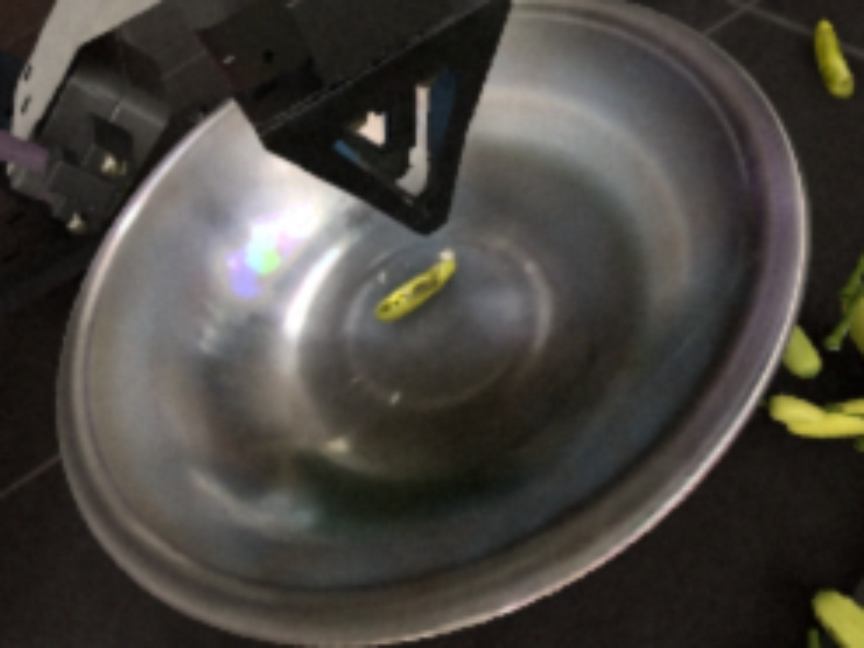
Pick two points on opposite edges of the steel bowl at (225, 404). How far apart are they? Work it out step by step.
Physical size ≈ 24.7 cm
Opposite edges: (66, 471), (807, 187)
Size in pixels = √((807 − 66)² + (471 − 187)²) = 794 px
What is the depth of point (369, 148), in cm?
20.0
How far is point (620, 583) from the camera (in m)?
0.183
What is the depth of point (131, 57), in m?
0.149
